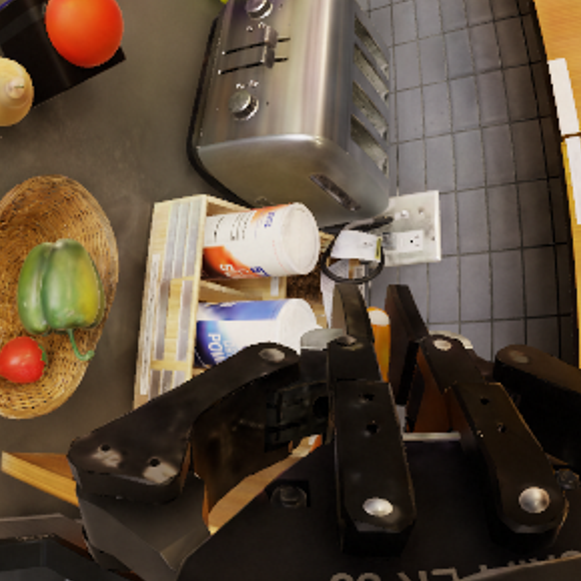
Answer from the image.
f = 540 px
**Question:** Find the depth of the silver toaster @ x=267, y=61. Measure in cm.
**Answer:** 64

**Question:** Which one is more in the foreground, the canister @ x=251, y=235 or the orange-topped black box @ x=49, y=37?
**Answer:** orange-topped black box

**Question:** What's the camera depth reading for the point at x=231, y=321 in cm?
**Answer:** 56

